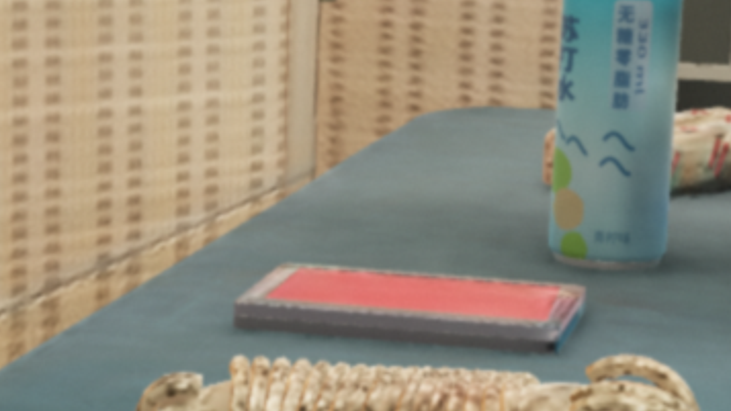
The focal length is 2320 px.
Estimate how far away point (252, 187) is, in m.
1.413
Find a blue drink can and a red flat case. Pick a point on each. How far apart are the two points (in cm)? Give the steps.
Blue drink can: at (617, 197), depth ~ 108.8 cm
Red flat case: at (496, 303), depth ~ 95.5 cm
Gap across the image ~ 8.5 cm
Depth gap = 108.8 - 95.5 = 13.3 cm
Straight-line distance = sqrt(gap across the image**2 + depth gap**2) = sqrt(8.5**2 + 13.3**2) = 15.8 cm
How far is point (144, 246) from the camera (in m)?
1.348
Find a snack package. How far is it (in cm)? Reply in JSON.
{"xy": [699, 160], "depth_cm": 133.2}
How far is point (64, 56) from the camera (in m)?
1.277
